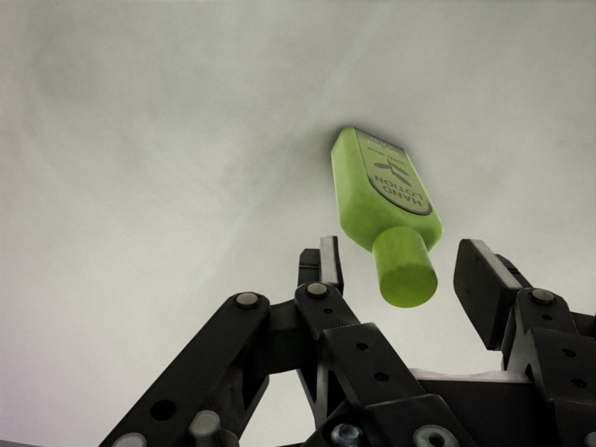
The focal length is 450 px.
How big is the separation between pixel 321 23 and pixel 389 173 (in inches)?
3.21

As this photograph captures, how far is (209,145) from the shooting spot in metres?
0.254

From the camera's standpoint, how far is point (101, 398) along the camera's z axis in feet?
1.251

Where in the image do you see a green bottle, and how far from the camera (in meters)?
(382, 199), 0.176 meters

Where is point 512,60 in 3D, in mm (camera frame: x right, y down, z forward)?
(107, -81, 224)

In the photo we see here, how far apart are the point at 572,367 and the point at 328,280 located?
6.2cm

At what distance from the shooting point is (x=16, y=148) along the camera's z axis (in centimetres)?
25.9

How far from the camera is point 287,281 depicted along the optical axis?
306 millimetres

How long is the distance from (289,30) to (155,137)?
0.094 metres

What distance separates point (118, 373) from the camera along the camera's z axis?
0.363 metres

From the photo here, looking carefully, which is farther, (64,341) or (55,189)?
(64,341)

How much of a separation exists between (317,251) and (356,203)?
0.105 feet

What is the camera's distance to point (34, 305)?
325mm

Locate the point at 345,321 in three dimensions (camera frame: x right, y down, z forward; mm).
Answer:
(11, 24, 108)

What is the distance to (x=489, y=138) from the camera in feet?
0.810

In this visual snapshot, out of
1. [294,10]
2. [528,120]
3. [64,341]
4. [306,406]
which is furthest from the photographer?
[306,406]

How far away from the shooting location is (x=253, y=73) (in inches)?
9.13

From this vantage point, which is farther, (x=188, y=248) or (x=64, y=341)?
(x=64, y=341)
